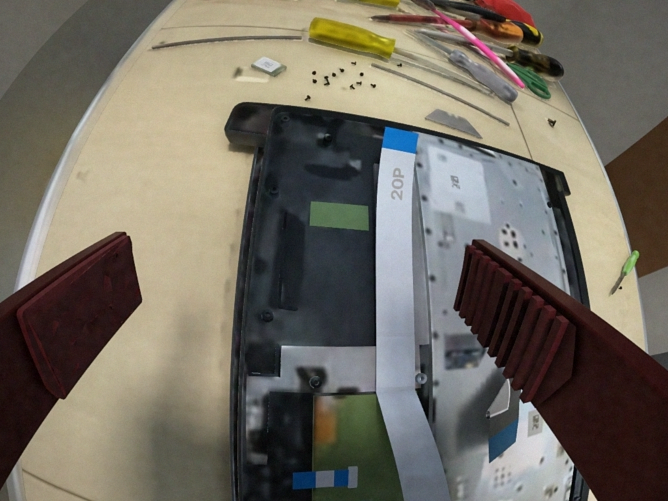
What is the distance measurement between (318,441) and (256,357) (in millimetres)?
47

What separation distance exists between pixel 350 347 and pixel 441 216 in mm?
90

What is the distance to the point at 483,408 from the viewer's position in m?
0.135

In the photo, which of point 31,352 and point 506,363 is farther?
point 506,363

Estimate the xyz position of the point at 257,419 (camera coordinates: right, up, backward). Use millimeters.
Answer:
(-33, -73, -117)

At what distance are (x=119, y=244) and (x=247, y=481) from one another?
4.48 inches

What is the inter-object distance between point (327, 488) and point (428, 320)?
0.315 ft

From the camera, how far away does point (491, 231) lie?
0.174 metres

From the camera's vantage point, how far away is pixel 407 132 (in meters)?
0.156

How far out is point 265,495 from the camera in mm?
107

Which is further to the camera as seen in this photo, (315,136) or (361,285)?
(315,136)

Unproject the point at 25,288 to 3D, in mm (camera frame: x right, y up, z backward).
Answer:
(-60, -7, -38)

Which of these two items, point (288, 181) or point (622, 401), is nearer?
point (622, 401)

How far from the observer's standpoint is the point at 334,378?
0.130 metres

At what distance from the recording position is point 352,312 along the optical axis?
145 mm

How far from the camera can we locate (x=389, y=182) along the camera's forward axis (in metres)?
0.158

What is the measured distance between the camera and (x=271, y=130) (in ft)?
0.561
